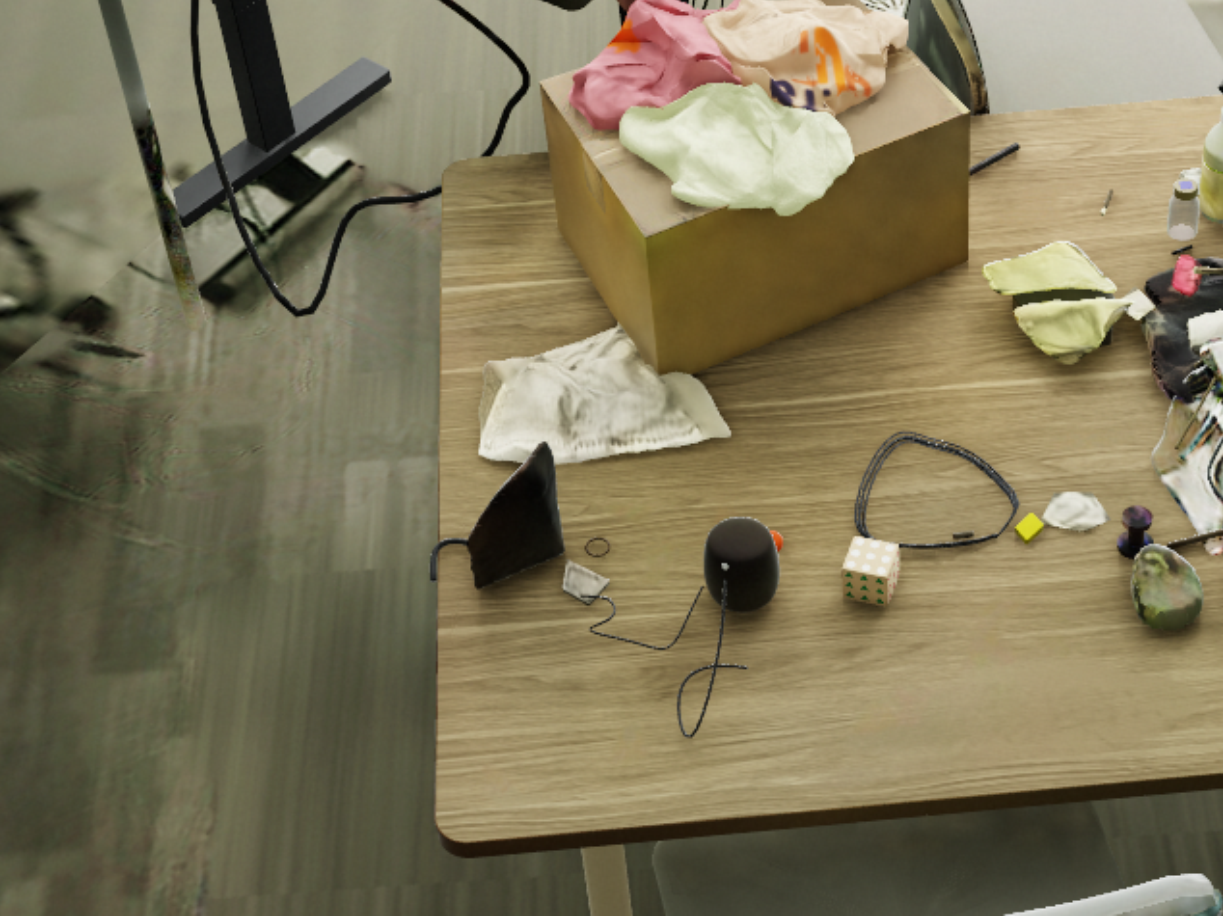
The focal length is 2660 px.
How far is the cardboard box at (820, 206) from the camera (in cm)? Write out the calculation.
True size: about 56.7 cm
Edge pixels: (557, 226), (968, 196)
Apparent size = sqrt((968 - 557)^2 + (226 - 196)^2) = 412 px
Distance = focal length * true size / apparent size = 2660 * 56.7 / 412 = 366.1 cm
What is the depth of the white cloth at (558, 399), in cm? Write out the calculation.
True size: about 28.5 cm
Edge pixels: (478, 412), (695, 378)
Apparent size = sqrt((695 - 478)^2 + (412 - 378)^2) = 220 px
Distance = focal length * true size / apparent size = 2660 * 28.5 / 220 = 344.6 cm
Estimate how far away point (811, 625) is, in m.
3.189
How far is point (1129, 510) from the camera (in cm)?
322.7
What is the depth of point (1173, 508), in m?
3.302
